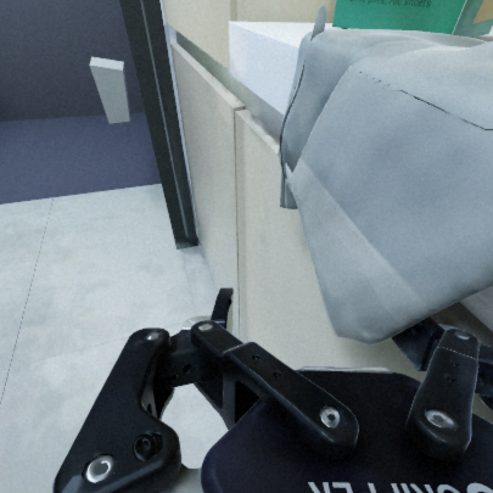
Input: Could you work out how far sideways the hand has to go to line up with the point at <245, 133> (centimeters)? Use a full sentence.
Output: The TCP must translate sideways to align with the point at <245, 133>, by 4 cm to the left.
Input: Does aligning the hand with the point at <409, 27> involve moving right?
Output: yes
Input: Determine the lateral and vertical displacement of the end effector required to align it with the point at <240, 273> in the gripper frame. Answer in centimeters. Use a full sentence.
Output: The alignment correction needed for the point at <240, 273> in the gripper's own frame is 6 cm to the left and 14 cm down.
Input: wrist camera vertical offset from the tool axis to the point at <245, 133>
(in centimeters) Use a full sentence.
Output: The vertical component of the point at <245, 133>'s offset from the gripper axis, in the wrist image, is 11 cm up.
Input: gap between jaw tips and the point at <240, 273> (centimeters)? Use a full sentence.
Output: The point at <240, 273> lies roughly 44 cm from the fingertips.
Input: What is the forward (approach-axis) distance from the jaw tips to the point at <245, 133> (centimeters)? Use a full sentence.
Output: The forward offset of the point at <245, 133> from the gripper's fingertips along the approach axis is 27 cm.
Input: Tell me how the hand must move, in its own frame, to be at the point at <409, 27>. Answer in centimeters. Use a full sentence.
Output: Measured from the fingertips in the gripper frame, the point at <409, 27> lies 11 cm to the right, 18 cm up and 17 cm forward.
